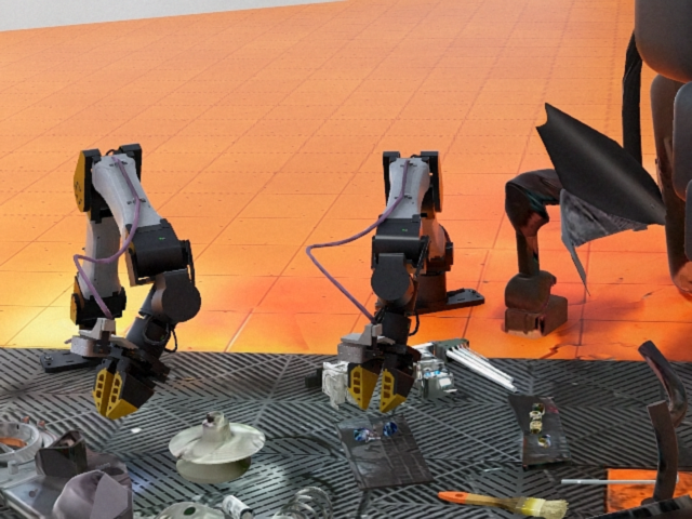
Is the surface at (x=437, y=289) out past 5 m from the camera? Write 1 for yes and 0 for no.
0
distance the coil spring at (x=321, y=493) and the surface at (x=89, y=241)
~0.70 m
Work out how far the surface at (x=657, y=191) is from the round pulley assembly at (x=220, y=460).
~0.82 m
From the camera's viewpoint, is the surface at (x=650, y=42) closer in than the round pulley assembly at (x=220, y=460)? Write 1 for yes and 0 for no.
0
Could you estimate how far the coil spring at (x=321, y=493) is from the camera?
~1.92 m
What depth does the camera see the surface at (x=657, y=191) at?
~2.32 m
Guess how far the surface at (x=147, y=249) is from the lens.
~2.09 m
